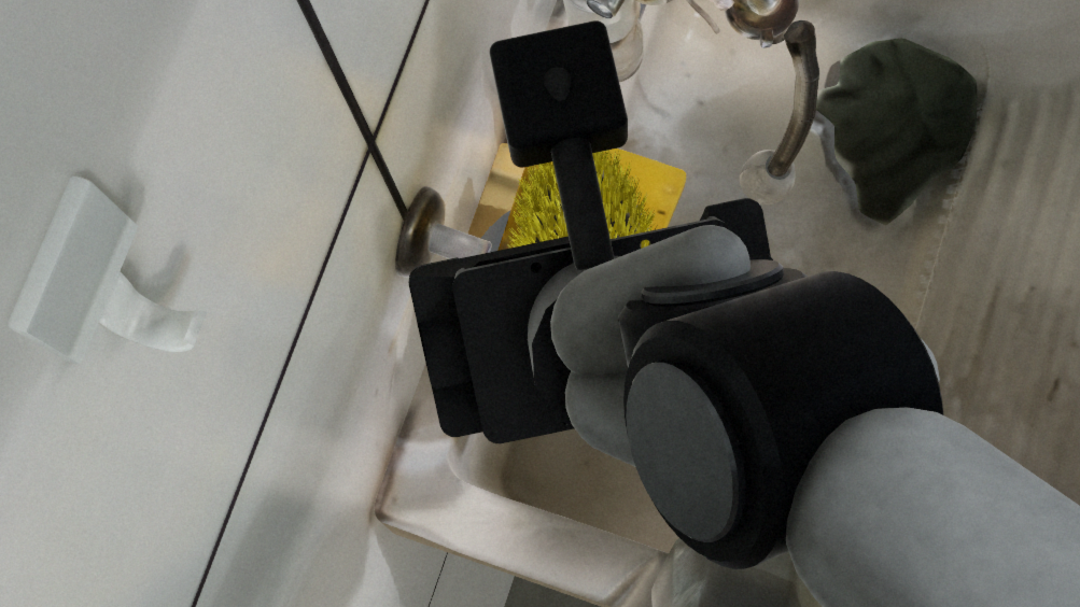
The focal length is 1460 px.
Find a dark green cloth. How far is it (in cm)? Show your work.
Pixel: (891, 157)
Opposite edges: (840, 164), (954, 61)
Apparent size = √((954 - 840)² + (164 - 61)²) = 154 px
True size ≈ 10.5 cm
Depth = focal length × true size / apparent size = 1460 × 10.5 / 154 = 99.5 cm
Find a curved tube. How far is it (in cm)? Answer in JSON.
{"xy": [771, 171], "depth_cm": 73.5}
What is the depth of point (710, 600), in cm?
65.3
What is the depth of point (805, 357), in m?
0.343
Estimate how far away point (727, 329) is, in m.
0.347
